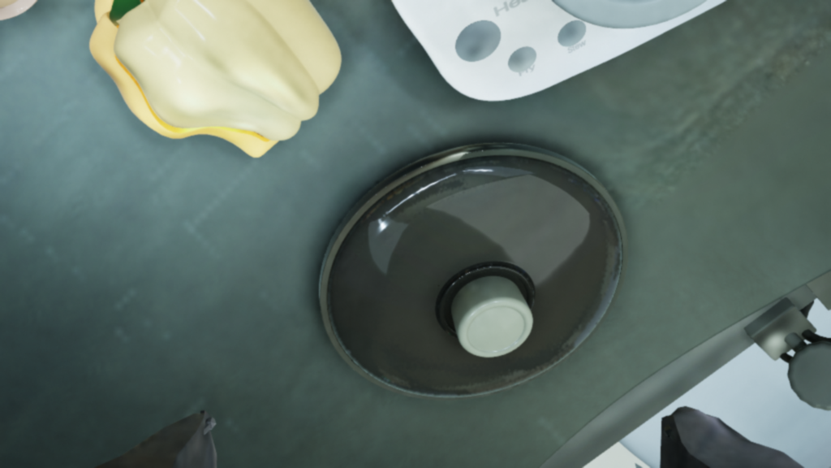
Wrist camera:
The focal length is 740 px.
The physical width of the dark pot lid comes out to 111 mm.
